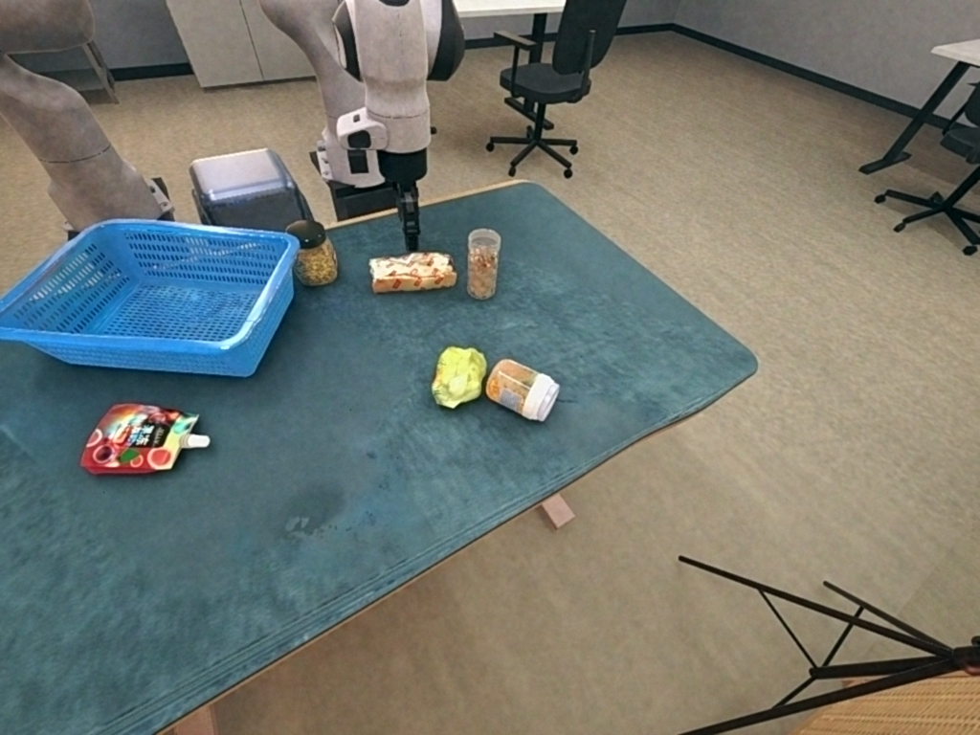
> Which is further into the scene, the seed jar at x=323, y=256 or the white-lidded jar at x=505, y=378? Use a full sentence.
From the camera's viewpoint, the farther of the seed jar at x=323, y=256 and the white-lidded jar at x=505, y=378 is the seed jar.
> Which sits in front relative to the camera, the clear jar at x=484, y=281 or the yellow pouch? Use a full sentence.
Between the clear jar at x=484, y=281 and the yellow pouch, the lens is nearest to the yellow pouch.
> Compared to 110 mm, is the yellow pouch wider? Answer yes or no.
no
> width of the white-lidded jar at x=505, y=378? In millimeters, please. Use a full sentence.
The white-lidded jar at x=505, y=378 measures 62 mm across.
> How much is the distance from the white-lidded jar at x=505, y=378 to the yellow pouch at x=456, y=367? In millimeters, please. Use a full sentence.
The direct distance between the white-lidded jar at x=505, y=378 and the yellow pouch at x=456, y=367 works out to 78 mm.
